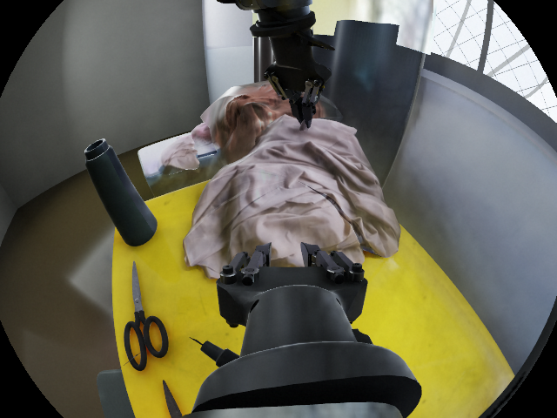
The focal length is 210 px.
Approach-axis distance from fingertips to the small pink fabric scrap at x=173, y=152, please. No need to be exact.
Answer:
9 inches
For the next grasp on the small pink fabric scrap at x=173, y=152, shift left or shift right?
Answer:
left
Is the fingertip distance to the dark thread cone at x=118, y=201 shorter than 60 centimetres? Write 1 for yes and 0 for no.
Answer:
1
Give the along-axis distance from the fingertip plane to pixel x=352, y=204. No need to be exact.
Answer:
3 inches
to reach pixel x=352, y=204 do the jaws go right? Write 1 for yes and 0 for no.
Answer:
1
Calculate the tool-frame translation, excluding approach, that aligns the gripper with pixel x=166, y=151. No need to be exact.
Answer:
left by 11 inches / up by 6 inches
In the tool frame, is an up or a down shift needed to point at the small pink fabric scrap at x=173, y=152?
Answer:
up
